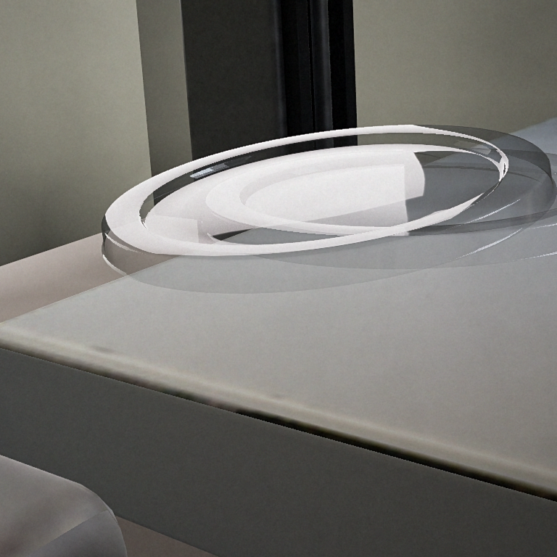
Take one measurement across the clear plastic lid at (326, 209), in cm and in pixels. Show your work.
True span ≈ 11.4 cm
Endpoints: (103, 241), (551, 177)
Apparent span = √((551 − 103)² + (241 − 177)²) = 453 px
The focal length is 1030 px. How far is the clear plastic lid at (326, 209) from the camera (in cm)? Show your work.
Distance = focal length × true span / apparent span = 1030 × 11.4 / 453 = 25.9 cm
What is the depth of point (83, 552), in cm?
14.4
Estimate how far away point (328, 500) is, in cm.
17.0
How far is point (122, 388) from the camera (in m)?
0.198
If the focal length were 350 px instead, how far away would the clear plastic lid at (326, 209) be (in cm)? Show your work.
Distance = focal length × true span / apparent span = 350 × 11.4 / 453 = 8.8 cm
